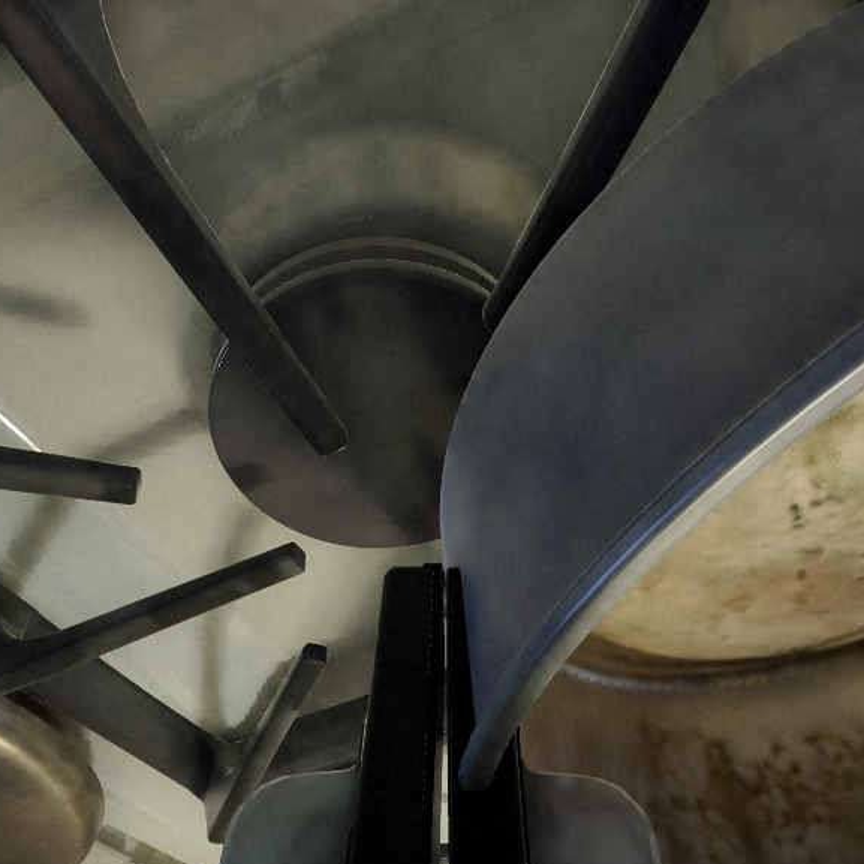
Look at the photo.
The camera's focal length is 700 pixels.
[INFO] jaw tip to the burner grate at (177, 741) distance: 18.1 cm.
